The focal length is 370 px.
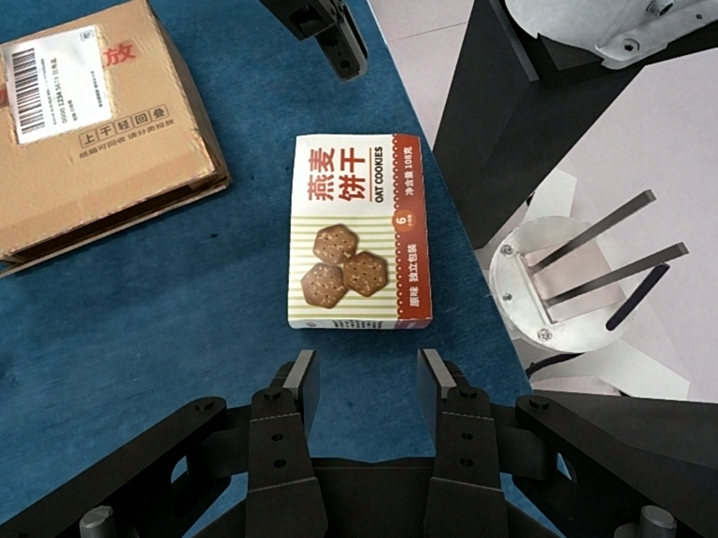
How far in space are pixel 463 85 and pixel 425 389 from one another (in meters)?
0.489

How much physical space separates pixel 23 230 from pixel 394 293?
0.844 feet

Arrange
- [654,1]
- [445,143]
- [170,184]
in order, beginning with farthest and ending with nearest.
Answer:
1. [445,143]
2. [654,1]
3. [170,184]

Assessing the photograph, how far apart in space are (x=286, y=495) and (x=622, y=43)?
1.485 ft

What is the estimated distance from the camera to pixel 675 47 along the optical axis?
1.150 ft

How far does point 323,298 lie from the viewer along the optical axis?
254mm

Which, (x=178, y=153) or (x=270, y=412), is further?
(x=178, y=153)

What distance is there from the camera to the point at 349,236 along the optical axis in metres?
0.271

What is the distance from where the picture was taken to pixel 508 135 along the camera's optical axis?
451mm

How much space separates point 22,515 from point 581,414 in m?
0.628

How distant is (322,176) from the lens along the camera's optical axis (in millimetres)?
285

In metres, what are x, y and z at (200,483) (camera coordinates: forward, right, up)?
(0.102, -0.044, -0.059)

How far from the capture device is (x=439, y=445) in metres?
0.078

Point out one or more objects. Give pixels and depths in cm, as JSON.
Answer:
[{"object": "cookie box", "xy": [361, 202], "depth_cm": 28.1}]

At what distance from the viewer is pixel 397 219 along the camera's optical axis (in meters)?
0.274

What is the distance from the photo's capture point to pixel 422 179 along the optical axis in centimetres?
28.1

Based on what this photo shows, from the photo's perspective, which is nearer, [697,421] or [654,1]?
[654,1]

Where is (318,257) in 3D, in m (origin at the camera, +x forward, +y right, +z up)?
(0.265, -0.029, 0.008)
